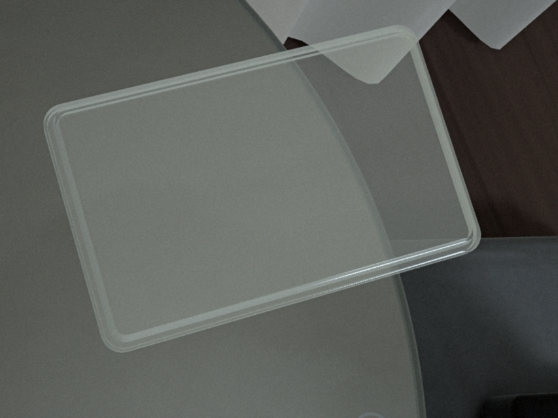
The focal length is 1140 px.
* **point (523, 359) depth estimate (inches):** 42.7
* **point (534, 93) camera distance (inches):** 53.1
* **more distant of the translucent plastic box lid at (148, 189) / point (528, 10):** point (528, 10)
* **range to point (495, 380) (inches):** 42.3
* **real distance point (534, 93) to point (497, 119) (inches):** 2.3
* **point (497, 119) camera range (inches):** 52.5
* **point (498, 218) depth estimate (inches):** 51.5
